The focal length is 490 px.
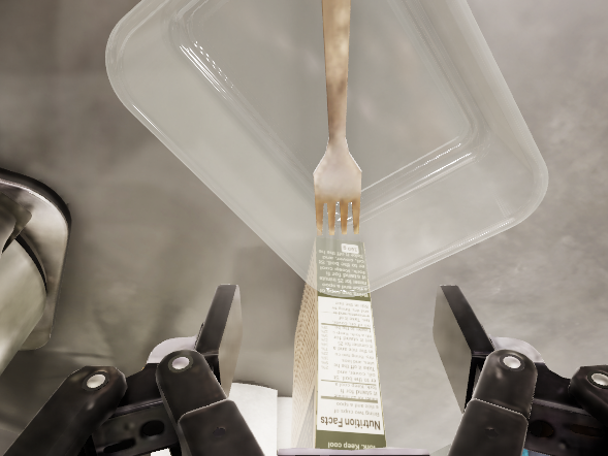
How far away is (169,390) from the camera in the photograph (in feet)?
0.364

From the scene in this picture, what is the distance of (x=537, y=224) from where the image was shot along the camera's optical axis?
0.309 meters

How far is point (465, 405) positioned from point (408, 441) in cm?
39.5

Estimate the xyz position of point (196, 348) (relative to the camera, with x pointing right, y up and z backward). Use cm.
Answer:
(-2.8, -3.2, -13.0)

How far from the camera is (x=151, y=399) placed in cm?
11.6

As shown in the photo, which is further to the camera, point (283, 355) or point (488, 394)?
point (283, 355)

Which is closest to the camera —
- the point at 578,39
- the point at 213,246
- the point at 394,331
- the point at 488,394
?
the point at 488,394

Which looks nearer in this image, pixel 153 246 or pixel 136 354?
pixel 153 246

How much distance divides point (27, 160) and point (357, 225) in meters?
0.194

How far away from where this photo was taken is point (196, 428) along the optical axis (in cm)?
9.5

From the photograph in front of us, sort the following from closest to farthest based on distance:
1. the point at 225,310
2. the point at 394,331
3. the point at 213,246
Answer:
the point at 225,310, the point at 213,246, the point at 394,331

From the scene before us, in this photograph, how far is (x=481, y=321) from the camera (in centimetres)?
37.0

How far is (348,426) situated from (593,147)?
20.2 centimetres

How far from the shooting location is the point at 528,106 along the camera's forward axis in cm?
25.9

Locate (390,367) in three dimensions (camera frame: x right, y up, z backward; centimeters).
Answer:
(7.2, -11.6, -41.0)

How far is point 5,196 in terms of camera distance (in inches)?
10.81

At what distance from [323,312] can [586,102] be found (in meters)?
0.178

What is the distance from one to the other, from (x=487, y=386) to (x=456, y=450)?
0.026 meters

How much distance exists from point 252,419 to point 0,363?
19.0cm

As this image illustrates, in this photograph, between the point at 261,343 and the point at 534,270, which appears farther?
the point at 261,343

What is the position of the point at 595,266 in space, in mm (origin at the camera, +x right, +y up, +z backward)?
(198, -26, -332)

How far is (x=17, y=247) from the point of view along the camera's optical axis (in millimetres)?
290

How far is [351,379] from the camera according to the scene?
0.239 m
